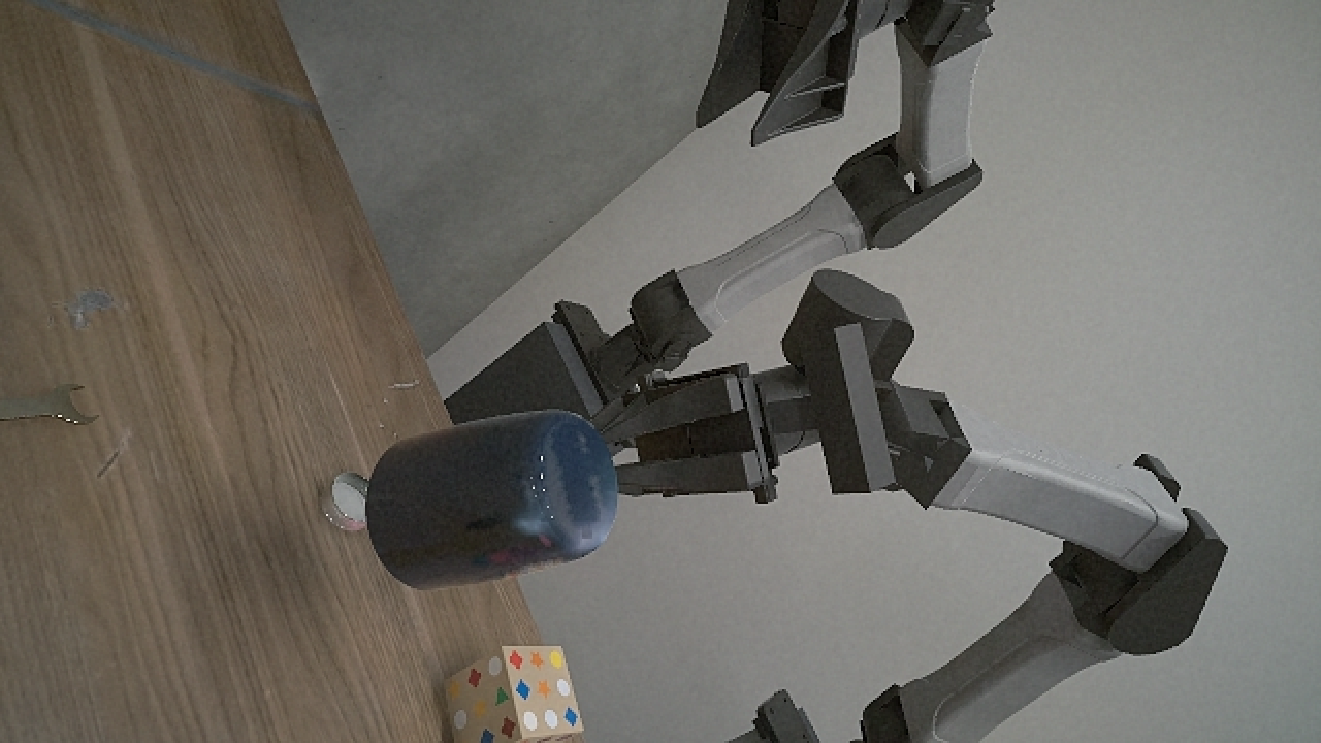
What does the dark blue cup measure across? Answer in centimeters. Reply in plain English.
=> 7.7 centimetres or so.
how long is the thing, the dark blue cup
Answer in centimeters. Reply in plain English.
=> Roughly 12.6 centimetres at its longest.
